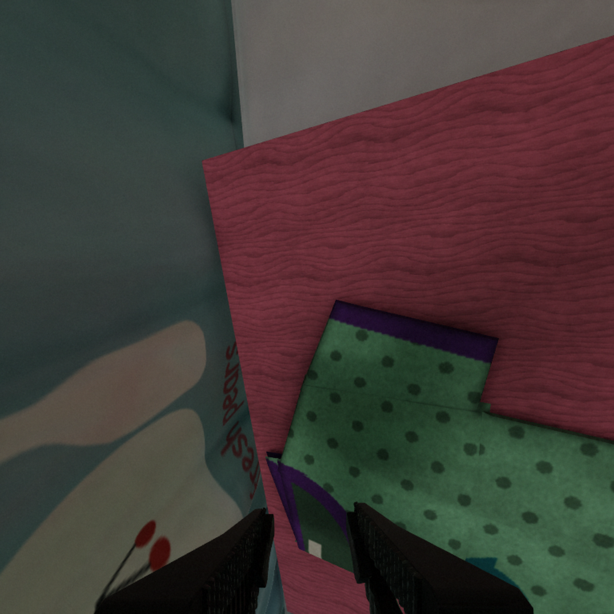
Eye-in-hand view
Prompt: quick check: point <605, 444> left or right of the tool tip
Response: Right.

Prompt: quick check: point <495, 302> left or right of the tool tip
Response: Right.

Prompt: quick check: point <257, 240> left or right of the tool tip
Response: Left.

